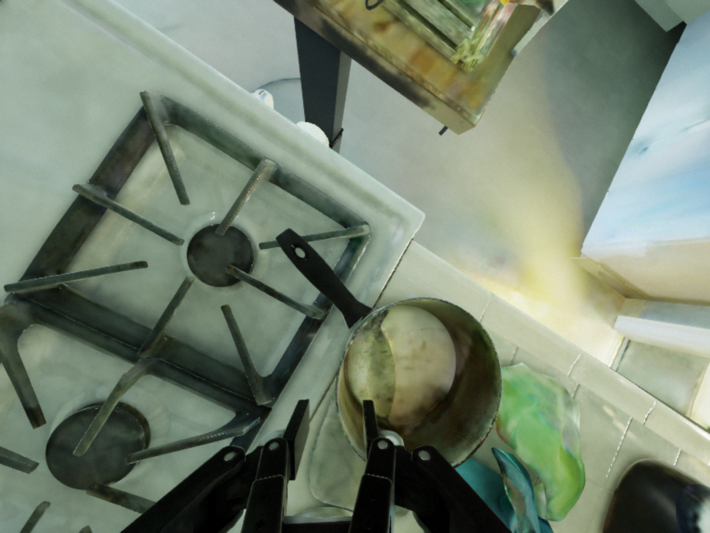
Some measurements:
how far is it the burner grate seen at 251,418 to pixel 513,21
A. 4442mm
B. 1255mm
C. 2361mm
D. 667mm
D. 667mm
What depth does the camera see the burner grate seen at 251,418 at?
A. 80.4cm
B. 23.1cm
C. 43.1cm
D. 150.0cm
B. 23.1cm
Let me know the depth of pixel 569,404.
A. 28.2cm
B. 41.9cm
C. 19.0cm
A. 28.2cm
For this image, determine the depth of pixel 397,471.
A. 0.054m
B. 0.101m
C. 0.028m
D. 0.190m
B. 0.101m
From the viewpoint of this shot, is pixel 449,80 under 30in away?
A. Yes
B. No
A. Yes
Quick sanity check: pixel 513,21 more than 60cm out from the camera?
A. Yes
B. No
B. No
